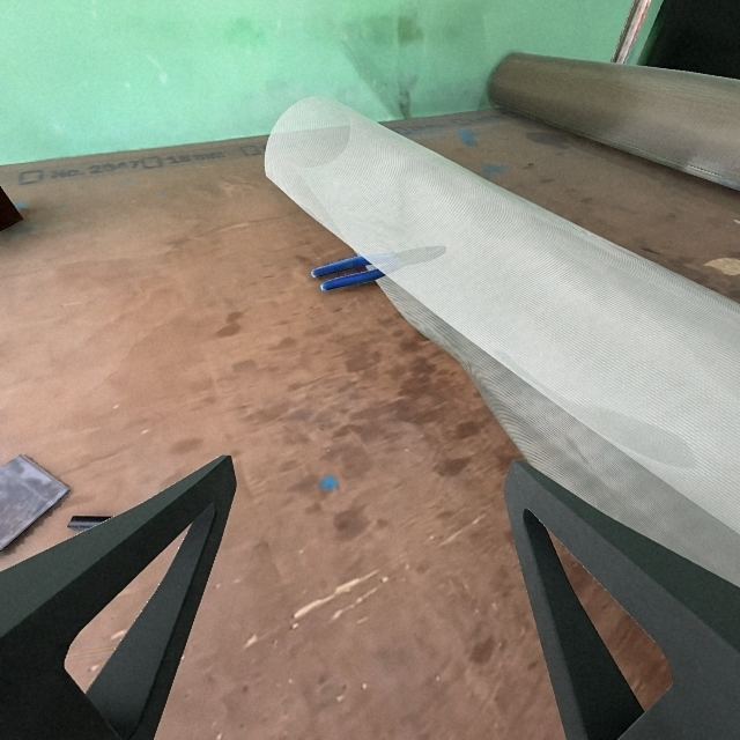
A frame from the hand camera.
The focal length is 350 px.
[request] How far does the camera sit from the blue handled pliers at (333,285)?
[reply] 18.9 inches
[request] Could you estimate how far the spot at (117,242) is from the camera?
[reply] 21.9 inches
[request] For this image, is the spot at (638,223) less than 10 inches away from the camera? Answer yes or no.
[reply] no
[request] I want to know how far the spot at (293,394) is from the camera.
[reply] 14.8 inches
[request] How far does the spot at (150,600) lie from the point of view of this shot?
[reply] 3.5 inches
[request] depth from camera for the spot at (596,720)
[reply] 2.9 inches
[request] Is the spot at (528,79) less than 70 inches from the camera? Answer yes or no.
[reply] yes
